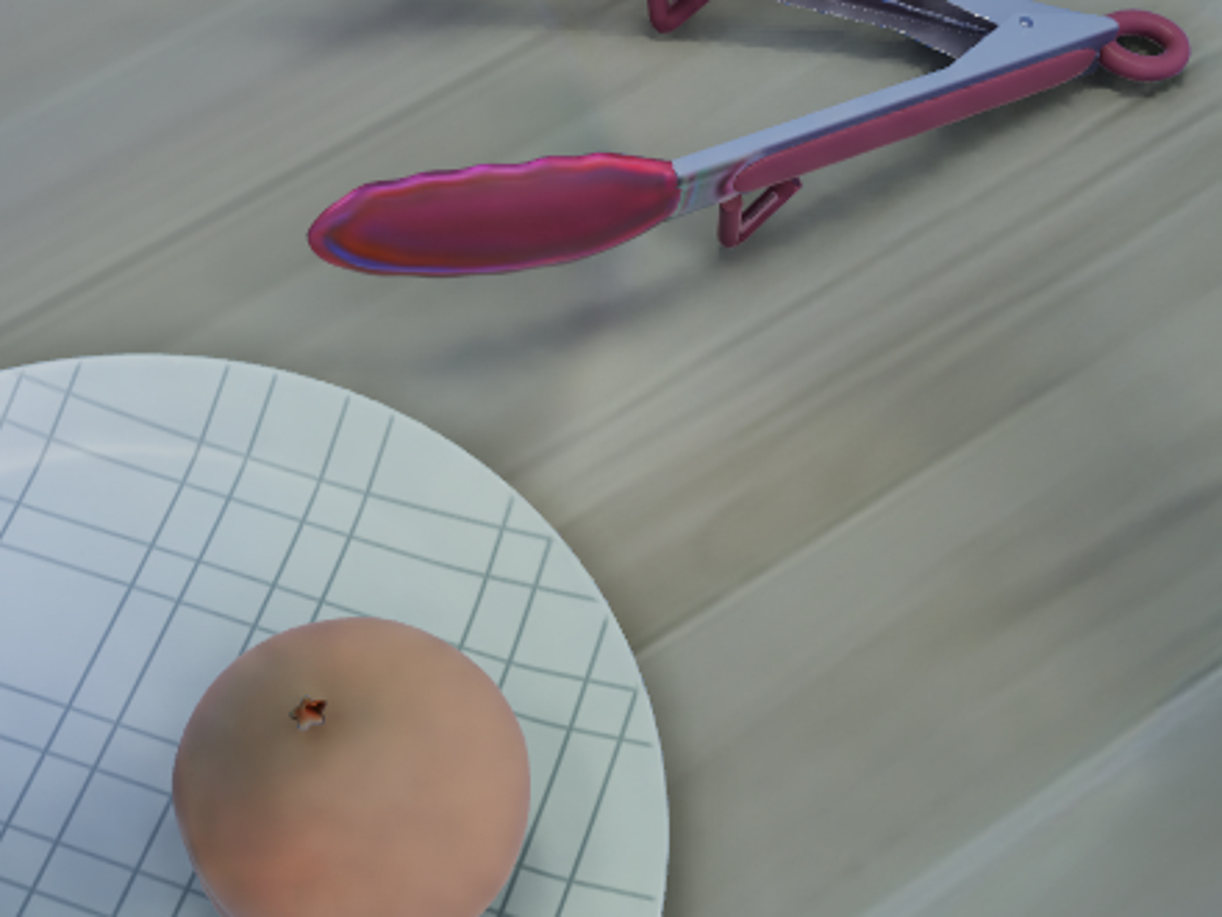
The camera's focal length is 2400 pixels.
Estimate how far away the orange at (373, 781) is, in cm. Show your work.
Physical size: about 7.3 cm
Opposite edges: (194, 871), (513, 711)
Size in the image = sqrt((513 - 194)^2 + (871 - 711)^2) = 357 px
Depth = focal length * physical size / size in the image = 2400 * 7.3 / 357 = 49.1 cm
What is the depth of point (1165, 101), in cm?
63.4
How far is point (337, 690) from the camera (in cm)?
48.0
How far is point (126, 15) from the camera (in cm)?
66.4
